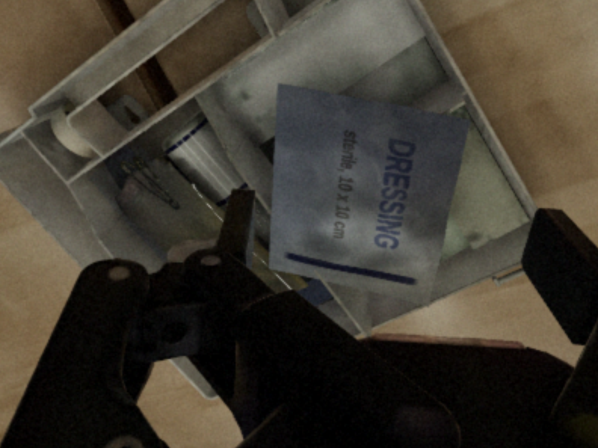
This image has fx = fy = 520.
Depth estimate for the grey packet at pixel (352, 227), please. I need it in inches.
Approximately 9.7 in
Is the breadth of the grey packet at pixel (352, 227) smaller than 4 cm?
No
